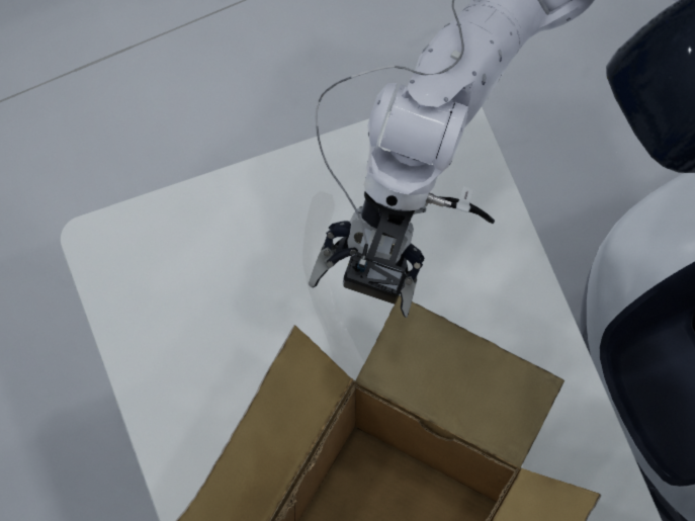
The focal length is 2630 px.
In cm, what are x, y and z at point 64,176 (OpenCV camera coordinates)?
(-44.6, -13.2, 413.6)

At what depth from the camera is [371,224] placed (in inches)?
119.68

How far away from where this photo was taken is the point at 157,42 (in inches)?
166.39

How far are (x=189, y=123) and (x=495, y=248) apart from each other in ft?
2.849

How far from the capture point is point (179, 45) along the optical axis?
422.5 centimetres

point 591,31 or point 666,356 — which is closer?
point 666,356

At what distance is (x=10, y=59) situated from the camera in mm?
4214

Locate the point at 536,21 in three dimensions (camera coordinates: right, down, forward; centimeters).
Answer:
(22.5, -28.5, 313.4)

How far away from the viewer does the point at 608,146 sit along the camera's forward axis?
416.0cm

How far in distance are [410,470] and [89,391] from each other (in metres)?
0.823

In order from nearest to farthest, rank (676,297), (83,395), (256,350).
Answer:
(256,350), (676,297), (83,395)

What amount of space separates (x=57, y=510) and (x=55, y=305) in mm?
330

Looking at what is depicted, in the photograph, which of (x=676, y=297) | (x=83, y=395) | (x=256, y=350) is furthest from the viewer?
(x=83, y=395)

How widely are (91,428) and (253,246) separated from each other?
2.124ft

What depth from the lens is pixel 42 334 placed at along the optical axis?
4.035 metres

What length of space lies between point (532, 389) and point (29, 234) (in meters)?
1.190

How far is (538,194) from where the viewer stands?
4128 millimetres

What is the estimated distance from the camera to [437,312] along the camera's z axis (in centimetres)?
341.9

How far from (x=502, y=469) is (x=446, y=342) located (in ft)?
0.554

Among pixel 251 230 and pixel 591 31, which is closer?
pixel 251 230

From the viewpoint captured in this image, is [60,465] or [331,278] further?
[60,465]

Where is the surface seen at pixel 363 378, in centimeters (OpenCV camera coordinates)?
(2.0, 14.5, 321.1)

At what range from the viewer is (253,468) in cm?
311.5
